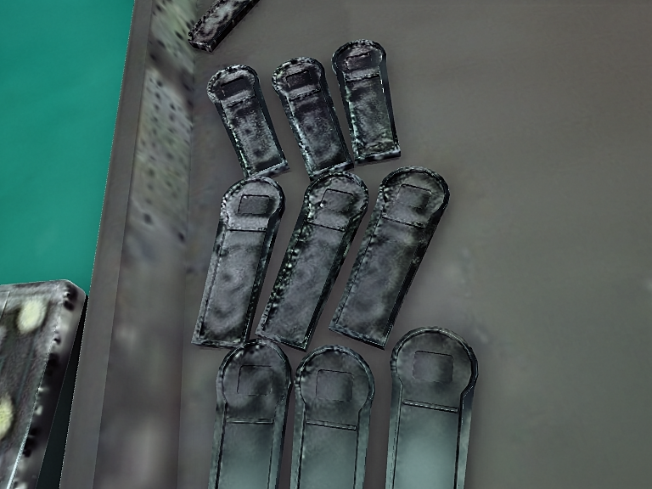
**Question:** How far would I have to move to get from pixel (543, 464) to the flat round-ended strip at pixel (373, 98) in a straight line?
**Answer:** 11.9 centimeters.

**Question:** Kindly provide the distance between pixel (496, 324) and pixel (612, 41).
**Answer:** 11.2 centimeters.

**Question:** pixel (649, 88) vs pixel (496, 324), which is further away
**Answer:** Pixel (649, 88).

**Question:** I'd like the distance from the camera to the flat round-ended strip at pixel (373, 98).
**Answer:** 16.0 centimeters.

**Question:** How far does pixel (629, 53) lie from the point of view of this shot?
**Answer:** 15.5 centimeters.

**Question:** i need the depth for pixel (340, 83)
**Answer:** 16.4 centimeters.

